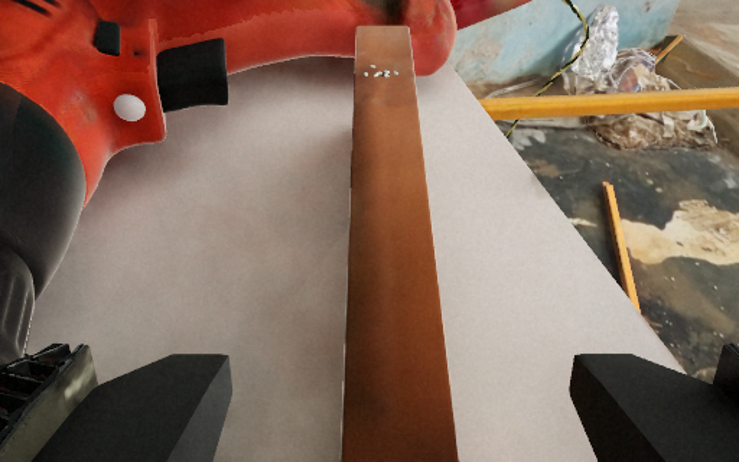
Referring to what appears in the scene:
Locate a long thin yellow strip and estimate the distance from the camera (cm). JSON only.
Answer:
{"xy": [611, 197], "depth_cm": 98.6}

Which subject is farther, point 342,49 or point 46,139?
point 342,49

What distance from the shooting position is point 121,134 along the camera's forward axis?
0.580ft

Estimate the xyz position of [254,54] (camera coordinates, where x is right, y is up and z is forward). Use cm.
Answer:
(-4.5, 6.9, 21.4)

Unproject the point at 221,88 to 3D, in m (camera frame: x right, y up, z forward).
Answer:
(-0.050, 0.048, 0.186)

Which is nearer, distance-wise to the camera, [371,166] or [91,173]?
[371,166]

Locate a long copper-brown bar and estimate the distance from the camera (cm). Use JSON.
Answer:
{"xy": [384, 417], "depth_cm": 8.9}

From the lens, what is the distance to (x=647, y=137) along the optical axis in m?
1.102

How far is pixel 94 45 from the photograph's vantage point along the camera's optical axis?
166 mm

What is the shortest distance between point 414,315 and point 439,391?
0.016 meters

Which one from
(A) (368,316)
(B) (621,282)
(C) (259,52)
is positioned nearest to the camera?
(A) (368,316)

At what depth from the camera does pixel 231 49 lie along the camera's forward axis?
0.204 meters

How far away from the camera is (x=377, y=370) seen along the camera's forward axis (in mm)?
95

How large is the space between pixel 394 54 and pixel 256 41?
0.211 feet

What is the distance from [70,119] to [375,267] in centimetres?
9.8

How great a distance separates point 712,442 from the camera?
6.5cm

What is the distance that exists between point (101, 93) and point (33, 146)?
0.122ft

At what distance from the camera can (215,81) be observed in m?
0.185

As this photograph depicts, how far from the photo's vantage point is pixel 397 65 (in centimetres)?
17.0
